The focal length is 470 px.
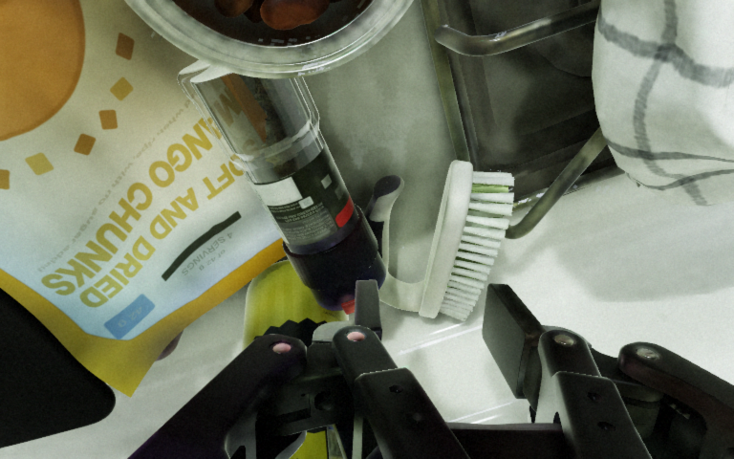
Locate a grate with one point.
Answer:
(457, 40)

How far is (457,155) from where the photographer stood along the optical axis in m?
0.232

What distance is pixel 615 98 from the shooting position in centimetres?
14.6

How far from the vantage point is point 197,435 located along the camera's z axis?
8.3 cm

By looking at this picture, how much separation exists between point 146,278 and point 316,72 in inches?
5.00

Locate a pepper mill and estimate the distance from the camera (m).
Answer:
(284, 167), 0.179 m

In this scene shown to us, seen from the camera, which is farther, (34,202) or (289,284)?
(289,284)

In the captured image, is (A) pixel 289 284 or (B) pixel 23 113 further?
(A) pixel 289 284

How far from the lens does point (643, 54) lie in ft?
0.430

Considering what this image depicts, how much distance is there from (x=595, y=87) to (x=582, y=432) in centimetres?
11.7

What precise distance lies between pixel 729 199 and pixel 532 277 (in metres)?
0.123

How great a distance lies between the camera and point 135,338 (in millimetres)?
217

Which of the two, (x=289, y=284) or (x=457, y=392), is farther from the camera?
(x=457, y=392)

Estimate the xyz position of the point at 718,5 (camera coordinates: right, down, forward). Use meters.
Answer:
(0.080, -0.051, 0.106)

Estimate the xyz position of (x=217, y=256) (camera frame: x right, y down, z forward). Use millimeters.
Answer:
(-73, 13, 228)

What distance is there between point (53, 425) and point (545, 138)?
0.296m

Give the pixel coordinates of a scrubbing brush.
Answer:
(466,188)

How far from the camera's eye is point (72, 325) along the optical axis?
0.624 feet

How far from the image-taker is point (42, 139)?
14.9 centimetres

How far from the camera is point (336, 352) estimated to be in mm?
114
